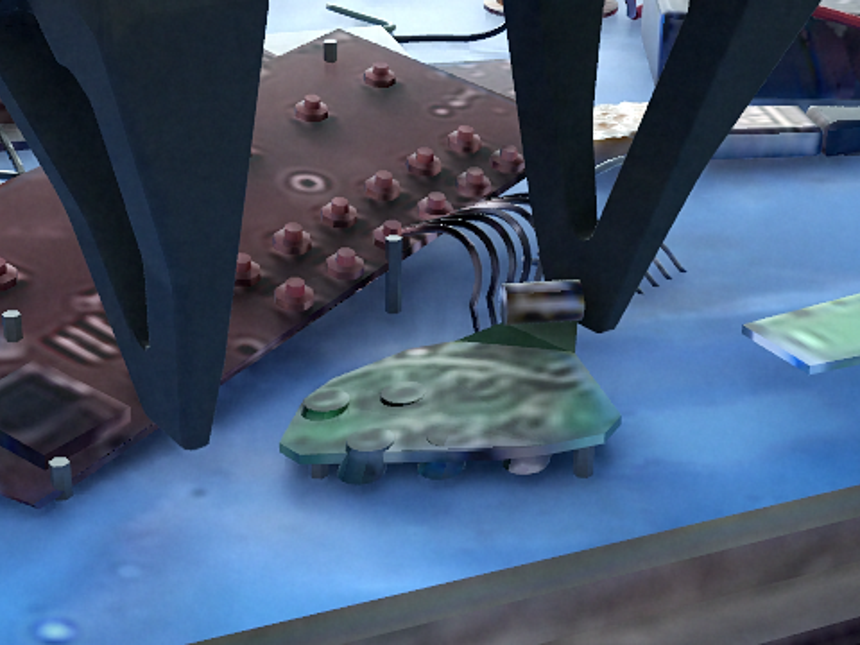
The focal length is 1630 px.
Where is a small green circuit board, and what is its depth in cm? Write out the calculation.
Pixel: (531, 407)
Endpoints: (319, 387), (594, 378)
Size in the image = sqrt((594 - 319)**2 + (387 - 378)**2) = 275 px
Physical size ~ 4.3 cm
Distance from the camera = focal length * physical size / size in the image = 1630 * 4.3 / 275 = 25.5 cm
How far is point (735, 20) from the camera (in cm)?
22.7
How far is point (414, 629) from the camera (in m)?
0.12
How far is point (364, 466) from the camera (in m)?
0.23
